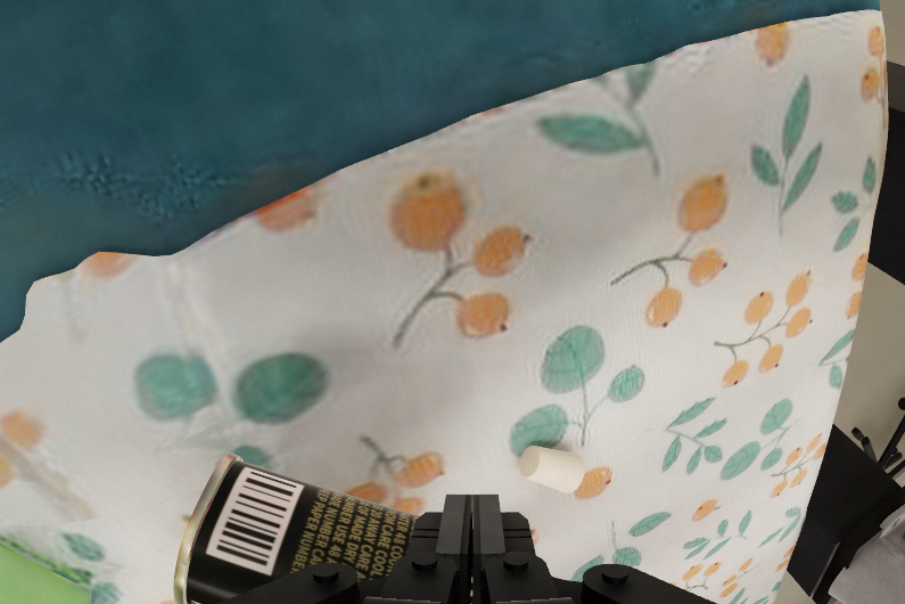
Determine whether the beige cork is within 10 in of the end-effector fingertips. Yes or no?
Yes
How far forward, along the gripper's axis, is point (91, 262) from the tips of the jaws?
Roughly 1 in
Are the gripper fingertips closer than 7 in to point (270, 241)? Yes or no?
Yes
Shift the hand to face point (91, 262): how much over and up or down?
Left: 5 in, then up: 3 in
